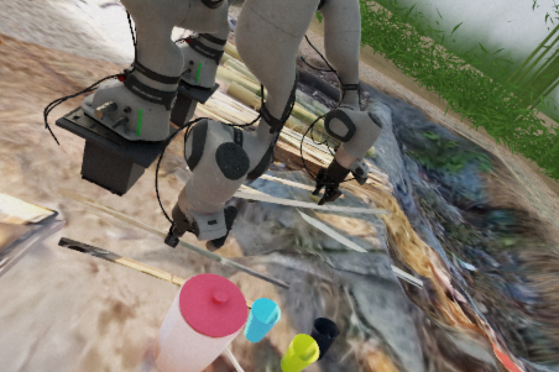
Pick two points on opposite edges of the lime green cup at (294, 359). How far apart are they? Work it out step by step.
True size: about 10.8 cm
Edge pixels: (283, 371), (314, 340)
Size in pixels = sqrt((314 - 283)^2 + (371 - 340)^2) = 44 px
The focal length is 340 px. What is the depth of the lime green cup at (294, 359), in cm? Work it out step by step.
Depth = focal length * true size / size in pixels = 340 * 10.8 / 44 = 83.5 cm
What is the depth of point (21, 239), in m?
0.720
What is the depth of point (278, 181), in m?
1.329
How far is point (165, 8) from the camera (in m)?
0.699
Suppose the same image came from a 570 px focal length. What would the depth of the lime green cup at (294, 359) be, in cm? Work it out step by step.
Depth = focal length * true size / size in pixels = 570 * 10.8 / 44 = 139.9 cm
